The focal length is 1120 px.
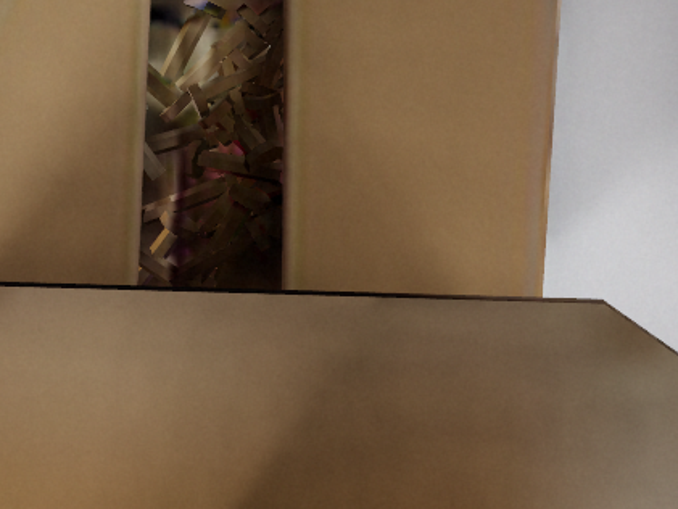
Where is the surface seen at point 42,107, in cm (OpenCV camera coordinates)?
(-3.7, -1.9, 14.1)

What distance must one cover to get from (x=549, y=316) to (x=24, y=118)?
0.281 ft

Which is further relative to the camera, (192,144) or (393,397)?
(192,144)

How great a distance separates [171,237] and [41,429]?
82 mm

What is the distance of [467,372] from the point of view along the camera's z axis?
7.9 cm

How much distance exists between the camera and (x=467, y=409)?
0.080 m

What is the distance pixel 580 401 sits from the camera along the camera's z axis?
3.12 inches

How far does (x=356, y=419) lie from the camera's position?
0.262 feet

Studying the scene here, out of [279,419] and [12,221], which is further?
[12,221]

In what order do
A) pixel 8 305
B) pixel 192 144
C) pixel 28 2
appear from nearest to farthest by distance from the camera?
1. pixel 8 305
2. pixel 28 2
3. pixel 192 144

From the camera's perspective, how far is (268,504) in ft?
0.264

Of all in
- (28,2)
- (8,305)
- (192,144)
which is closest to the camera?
(8,305)

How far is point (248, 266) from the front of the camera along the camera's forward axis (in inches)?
6.48

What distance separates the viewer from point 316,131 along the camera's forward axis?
0.465 feet

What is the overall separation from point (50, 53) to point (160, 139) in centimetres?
2.4

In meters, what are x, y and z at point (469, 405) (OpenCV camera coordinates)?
(0.009, 0.011, 0.079)

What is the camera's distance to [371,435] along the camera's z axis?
0.262 ft

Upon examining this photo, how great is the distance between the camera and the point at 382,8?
14.0 cm

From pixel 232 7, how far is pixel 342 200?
0.036 m

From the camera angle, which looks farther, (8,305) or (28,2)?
(28,2)

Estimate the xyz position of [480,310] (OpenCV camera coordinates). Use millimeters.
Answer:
(10, 4, 79)

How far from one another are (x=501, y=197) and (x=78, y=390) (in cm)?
7.7
